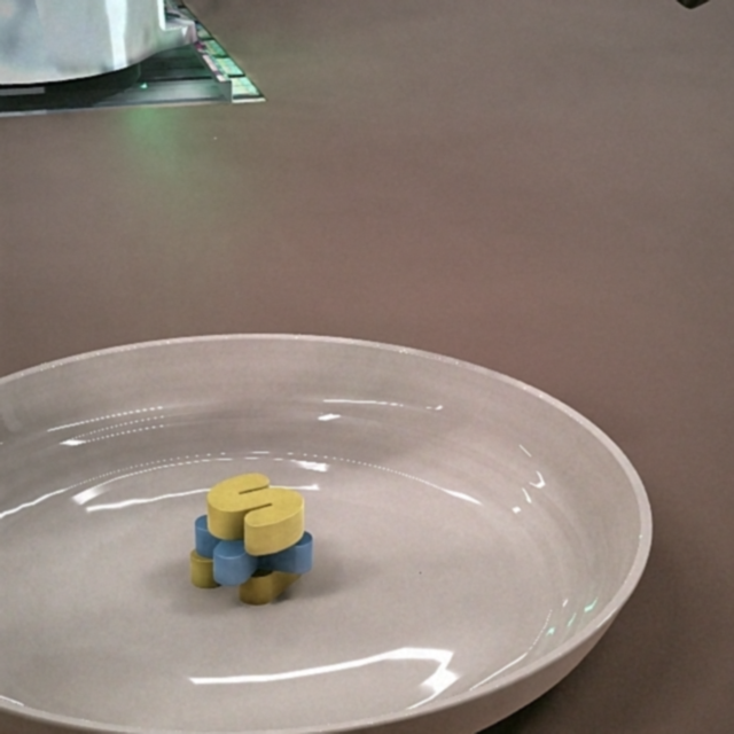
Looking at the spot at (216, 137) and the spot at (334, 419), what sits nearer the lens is the spot at (334, 419).
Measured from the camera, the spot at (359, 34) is 98 centimeters away.
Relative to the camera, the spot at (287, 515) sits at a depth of 42 centimeters.
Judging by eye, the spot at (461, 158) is 78 centimeters from the camera.
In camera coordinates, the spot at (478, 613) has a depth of 43 centimeters.
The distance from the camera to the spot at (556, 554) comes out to 45 centimeters.
